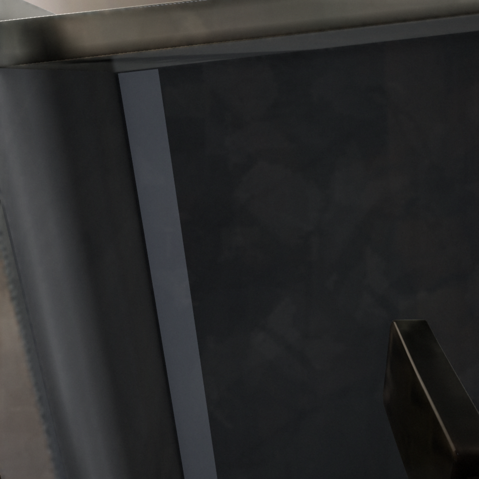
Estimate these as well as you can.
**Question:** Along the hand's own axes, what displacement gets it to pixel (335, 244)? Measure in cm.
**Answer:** It's 8.1 cm to the right, 10.6 cm down and 25.9 cm forward.

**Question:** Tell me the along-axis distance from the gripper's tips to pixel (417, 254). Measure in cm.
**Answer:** Pixel (417, 254): 26.2 cm.

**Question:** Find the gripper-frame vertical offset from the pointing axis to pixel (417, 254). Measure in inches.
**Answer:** In the end effector's frame, the vertical correction needed to align with pixel (417, 254) is 4.5 in down.

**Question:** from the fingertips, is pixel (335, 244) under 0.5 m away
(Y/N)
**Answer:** Y

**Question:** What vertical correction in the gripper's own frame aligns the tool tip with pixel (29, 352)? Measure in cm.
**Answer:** For the arm to point straight at pixel (29, 352), its up/down shift in the gripper's frame is 2.1 cm down.

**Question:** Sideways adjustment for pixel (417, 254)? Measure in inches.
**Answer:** Should be 5.6 in to the right.

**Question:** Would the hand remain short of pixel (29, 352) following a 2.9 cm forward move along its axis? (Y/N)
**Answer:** N

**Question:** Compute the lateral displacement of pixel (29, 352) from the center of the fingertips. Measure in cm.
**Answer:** Around 4.5 cm to the left.

